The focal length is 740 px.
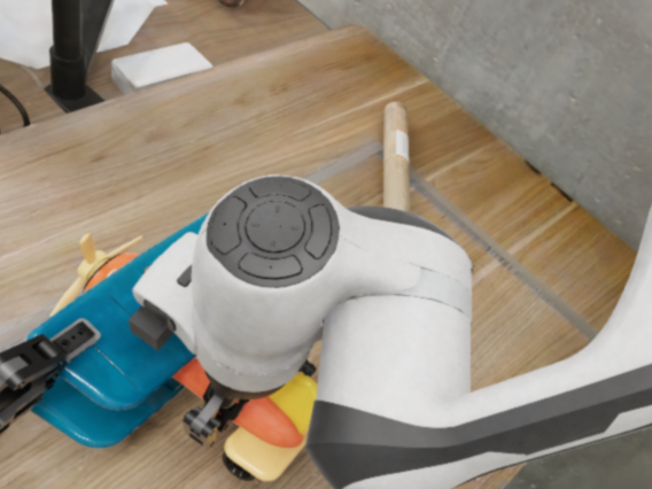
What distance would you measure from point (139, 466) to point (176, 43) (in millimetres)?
758

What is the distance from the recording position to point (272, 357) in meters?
0.48

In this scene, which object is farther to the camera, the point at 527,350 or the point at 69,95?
the point at 69,95

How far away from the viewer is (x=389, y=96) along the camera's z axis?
1.25m

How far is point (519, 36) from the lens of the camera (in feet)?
3.84

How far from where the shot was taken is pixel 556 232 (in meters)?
1.14

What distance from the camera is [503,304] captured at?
3.287 feet

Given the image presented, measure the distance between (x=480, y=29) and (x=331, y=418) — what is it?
95.6 cm

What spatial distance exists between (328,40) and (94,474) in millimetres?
857

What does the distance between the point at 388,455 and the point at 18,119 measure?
33.43 inches

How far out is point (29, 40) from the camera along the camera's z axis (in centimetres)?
116.9

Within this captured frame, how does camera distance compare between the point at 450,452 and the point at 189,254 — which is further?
the point at 189,254

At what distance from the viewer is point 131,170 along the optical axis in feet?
3.27

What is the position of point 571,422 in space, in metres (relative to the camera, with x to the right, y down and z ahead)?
(0.120, 0.088, 0.345)

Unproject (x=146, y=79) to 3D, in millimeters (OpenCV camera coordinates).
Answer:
(-255, -234, 1128)

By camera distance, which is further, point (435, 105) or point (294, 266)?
point (435, 105)

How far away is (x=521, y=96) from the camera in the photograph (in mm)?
1209
